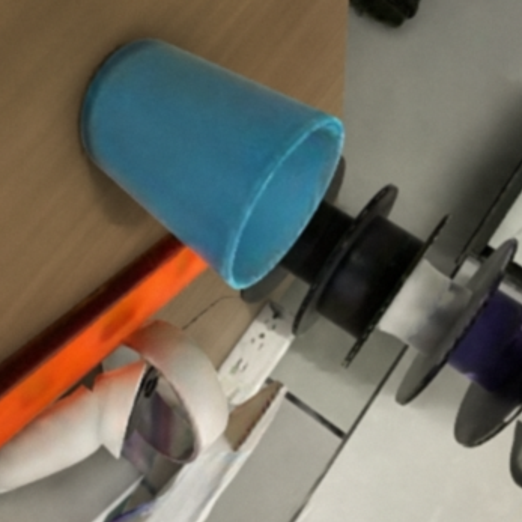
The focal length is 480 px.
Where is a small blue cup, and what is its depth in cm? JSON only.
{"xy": [212, 169], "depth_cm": 15.8}
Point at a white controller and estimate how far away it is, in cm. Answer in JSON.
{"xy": [131, 394], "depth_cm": 26.0}
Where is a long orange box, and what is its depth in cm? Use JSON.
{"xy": [113, 303], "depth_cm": 25.9}
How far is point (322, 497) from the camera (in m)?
0.659
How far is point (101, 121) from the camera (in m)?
0.176
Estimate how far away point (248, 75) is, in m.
0.274
